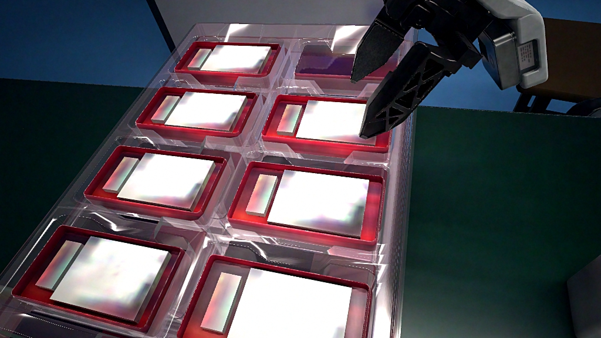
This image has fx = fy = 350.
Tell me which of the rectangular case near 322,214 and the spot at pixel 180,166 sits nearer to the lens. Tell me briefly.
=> It looks like the rectangular case near 322,214 is nearer.
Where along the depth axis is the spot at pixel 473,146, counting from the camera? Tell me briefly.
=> It's about 440 mm away.
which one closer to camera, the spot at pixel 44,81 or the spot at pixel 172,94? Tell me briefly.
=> The spot at pixel 172,94 is in front.
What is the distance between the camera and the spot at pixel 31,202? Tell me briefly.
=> That's 475 mm.
